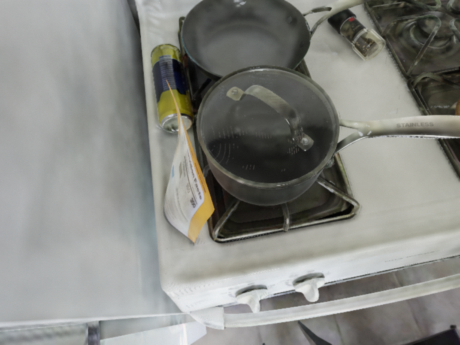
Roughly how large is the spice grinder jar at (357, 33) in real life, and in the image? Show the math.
Actual size ≈ 8.7 cm
Edges: (345, 21), (378, 54)
Size in pixels = √((378 − 345)² + (54 − 21)²) = 47 px
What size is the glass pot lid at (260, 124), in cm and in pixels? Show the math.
Actual size ≈ 16.6 cm
Edges: (198, 109), (337, 143)
Size in pixels = √((337 − 198)² + (143 − 109)²) = 143 px
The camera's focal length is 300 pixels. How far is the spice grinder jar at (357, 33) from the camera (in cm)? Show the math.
Distance = focal length × actual size ÷ size in pixels = 300 × 8.7 ÷ 47 = 55.5 cm
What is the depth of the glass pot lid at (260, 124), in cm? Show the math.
Distance = focal length × actual size ÷ size in pixels = 300 × 16.6 ÷ 143 = 34.8 cm
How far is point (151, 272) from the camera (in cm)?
47.6
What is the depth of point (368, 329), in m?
1.171
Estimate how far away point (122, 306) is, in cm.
33.2
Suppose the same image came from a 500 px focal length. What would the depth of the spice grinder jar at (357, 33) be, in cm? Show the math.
Distance = focal length × actual size ÷ size in pixels = 500 × 8.7 ÷ 47 = 92.6 cm
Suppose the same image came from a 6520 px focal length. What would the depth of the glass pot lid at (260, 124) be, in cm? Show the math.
Distance = focal length × actual size ÷ size in pixels = 6520 × 16.6 ÷ 143 = 756.9 cm
